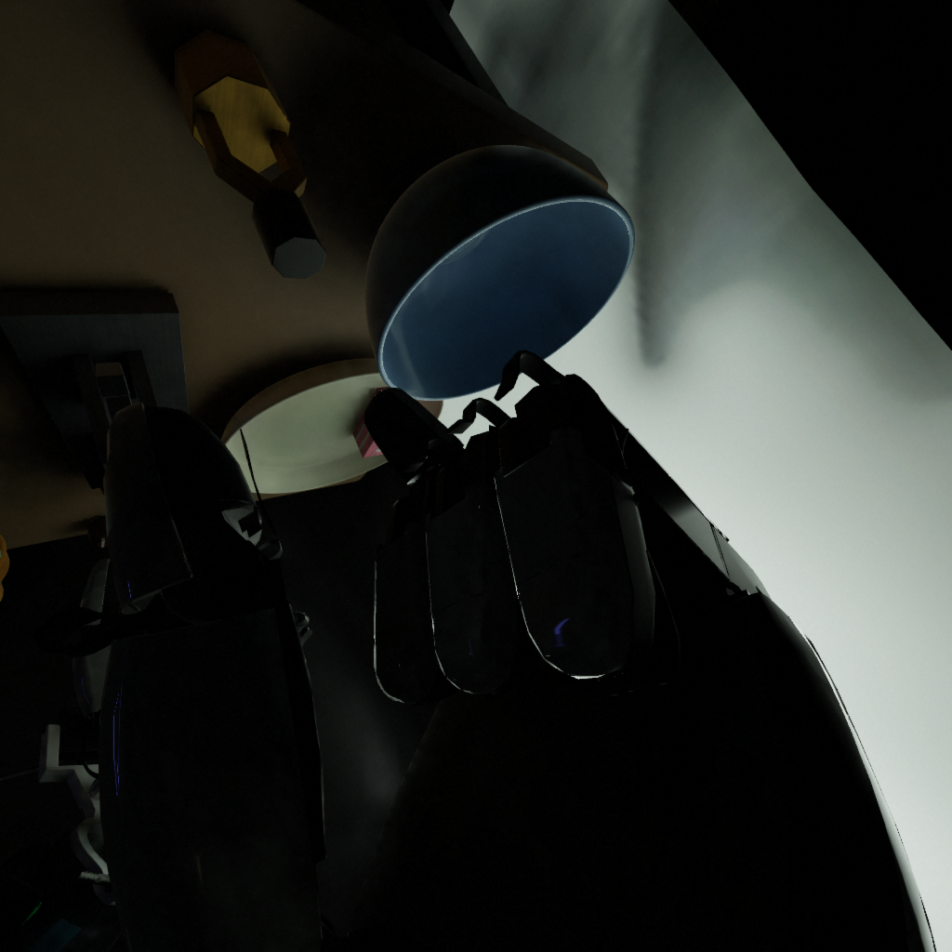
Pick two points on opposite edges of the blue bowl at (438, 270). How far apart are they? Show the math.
Real span ≈ 13.3 cm
Opposite edges: (380, 374), (582, 172)
Span in pixels = sqrt((582 - 380)^2 + (374 - 172)^2) = 286 px
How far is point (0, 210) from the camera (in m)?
0.161
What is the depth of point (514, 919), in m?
0.060
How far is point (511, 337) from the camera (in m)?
0.308
